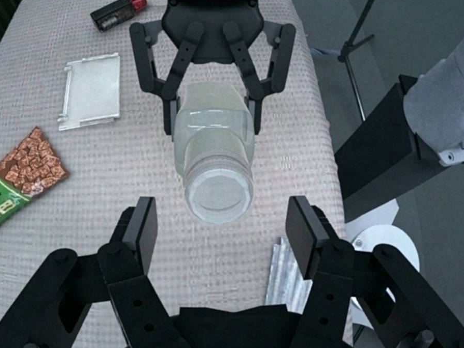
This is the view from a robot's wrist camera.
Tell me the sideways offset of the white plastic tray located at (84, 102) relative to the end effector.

Should be 20.0 cm left.

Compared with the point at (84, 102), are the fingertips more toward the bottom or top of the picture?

The fingertips are closer to the bottom edge than the point at (84, 102).

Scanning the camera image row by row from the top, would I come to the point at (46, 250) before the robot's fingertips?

No.

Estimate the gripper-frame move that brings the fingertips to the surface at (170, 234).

The hand-frame displacement from the fingertips to the surface at (170, 234) is 5.3 cm left, 15.2 cm down and 18.3 cm forward.

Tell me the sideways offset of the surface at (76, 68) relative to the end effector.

Should be 23.0 cm left.

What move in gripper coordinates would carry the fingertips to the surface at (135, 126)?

It's 11.2 cm left, 4.4 cm down and 29.2 cm forward in the gripper's frame.

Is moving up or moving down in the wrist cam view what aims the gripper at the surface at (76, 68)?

Direction: up.

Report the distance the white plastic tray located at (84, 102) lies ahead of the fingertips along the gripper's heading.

Around 32.0 cm to go.

